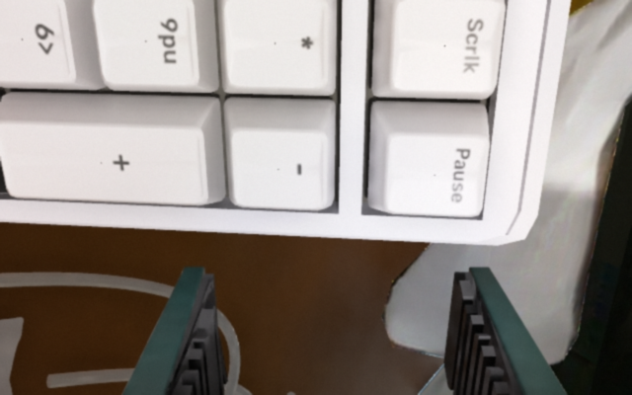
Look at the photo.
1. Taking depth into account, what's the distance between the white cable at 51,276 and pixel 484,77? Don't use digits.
one hundred sixty-three millimetres
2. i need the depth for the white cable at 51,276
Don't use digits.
one hundred ninety-seven millimetres
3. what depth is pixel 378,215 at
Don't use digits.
one hundred four millimetres
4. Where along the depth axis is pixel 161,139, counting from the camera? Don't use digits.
ninety-five millimetres
